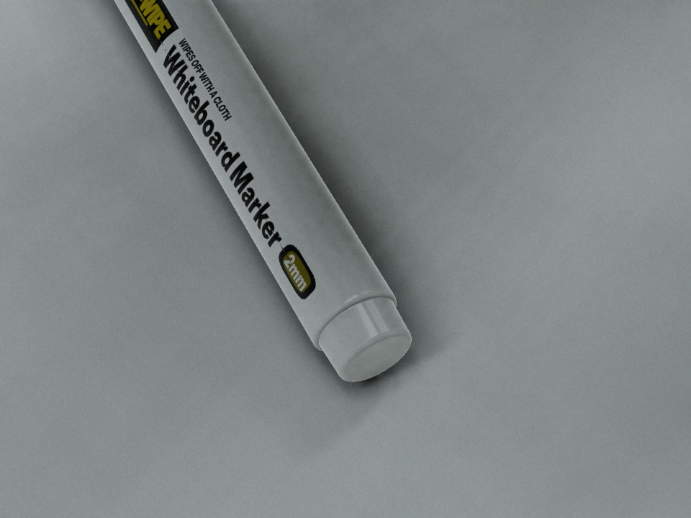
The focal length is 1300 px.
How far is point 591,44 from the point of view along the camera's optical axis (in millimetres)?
249

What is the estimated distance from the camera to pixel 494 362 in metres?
0.208

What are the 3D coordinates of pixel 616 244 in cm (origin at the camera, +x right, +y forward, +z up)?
(4.6, 22.3, 0.2)

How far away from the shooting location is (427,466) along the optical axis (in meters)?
0.197

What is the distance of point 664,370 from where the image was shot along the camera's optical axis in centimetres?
21.0

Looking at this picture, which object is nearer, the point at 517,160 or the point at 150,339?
the point at 150,339

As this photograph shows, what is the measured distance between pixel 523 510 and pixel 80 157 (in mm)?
96

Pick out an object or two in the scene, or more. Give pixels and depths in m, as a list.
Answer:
- white marker pen (176, 50): 0.221 m

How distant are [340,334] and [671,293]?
0.060m

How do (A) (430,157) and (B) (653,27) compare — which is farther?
(B) (653,27)

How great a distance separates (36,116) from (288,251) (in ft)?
0.193

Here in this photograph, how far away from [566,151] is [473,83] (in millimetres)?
22

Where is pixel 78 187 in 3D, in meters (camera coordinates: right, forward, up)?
(-0.046, 0.221, 0.012)

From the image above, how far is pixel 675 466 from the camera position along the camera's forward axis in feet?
0.658

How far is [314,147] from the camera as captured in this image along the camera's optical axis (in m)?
0.230

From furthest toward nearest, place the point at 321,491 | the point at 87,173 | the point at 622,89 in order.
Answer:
the point at 622,89 > the point at 87,173 > the point at 321,491

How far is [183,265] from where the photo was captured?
21.4 cm

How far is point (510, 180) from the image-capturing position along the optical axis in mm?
229
